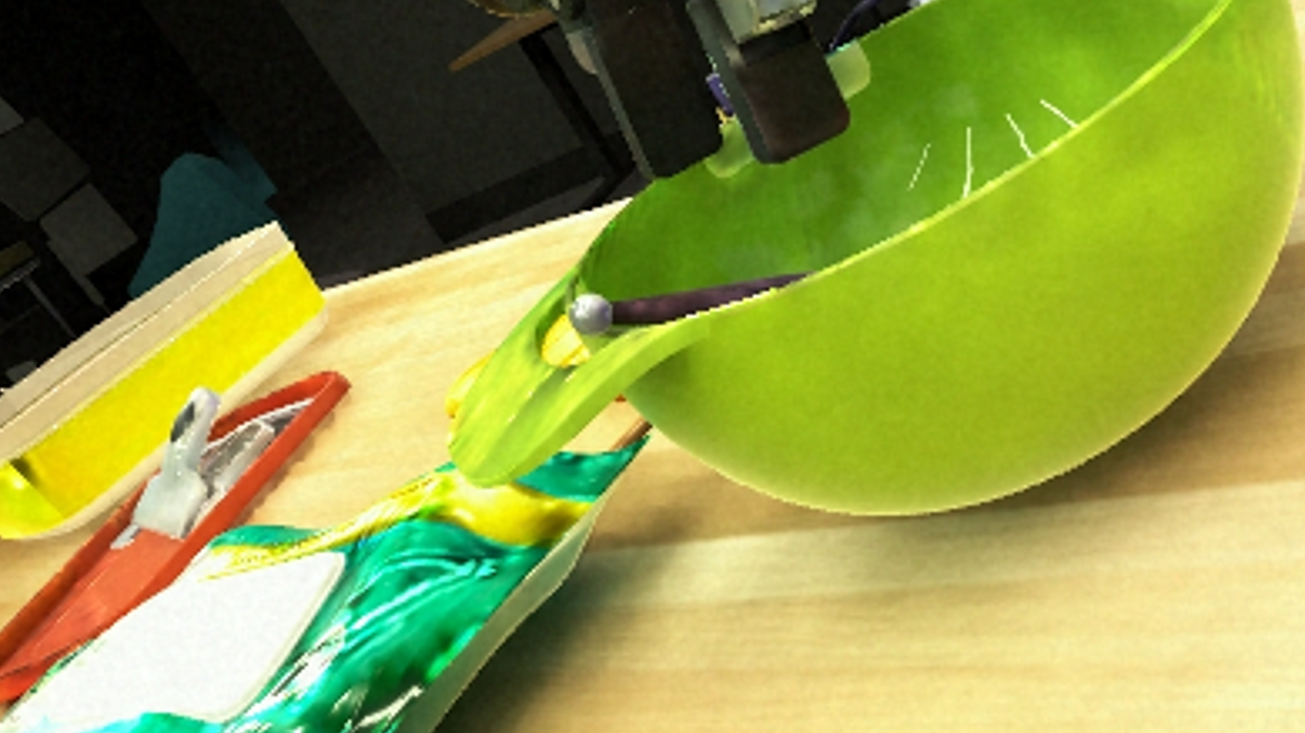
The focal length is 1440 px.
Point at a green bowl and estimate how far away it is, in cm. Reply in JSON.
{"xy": [1129, 118], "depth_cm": 27.2}
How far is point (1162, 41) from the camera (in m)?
0.400
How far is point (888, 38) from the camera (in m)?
0.435
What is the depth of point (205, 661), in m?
0.402
